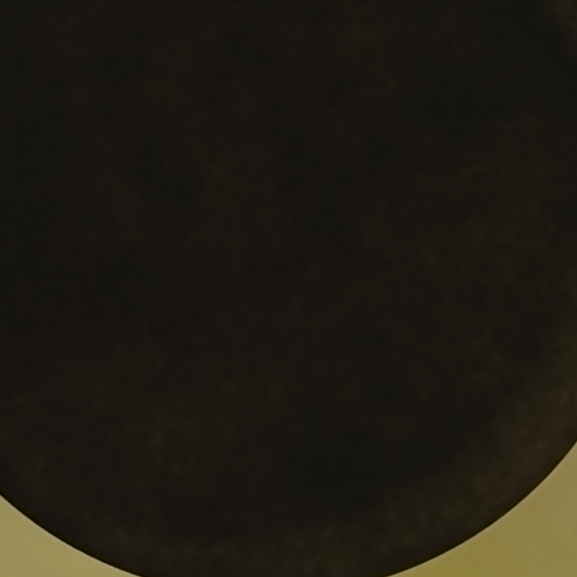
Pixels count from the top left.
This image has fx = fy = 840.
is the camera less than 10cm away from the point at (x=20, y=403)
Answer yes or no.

no

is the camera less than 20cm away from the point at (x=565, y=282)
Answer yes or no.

no

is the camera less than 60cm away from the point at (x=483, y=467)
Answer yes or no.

yes

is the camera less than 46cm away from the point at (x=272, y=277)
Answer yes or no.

yes

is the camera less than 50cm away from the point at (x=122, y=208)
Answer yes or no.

yes

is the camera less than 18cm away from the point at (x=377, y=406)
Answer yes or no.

no

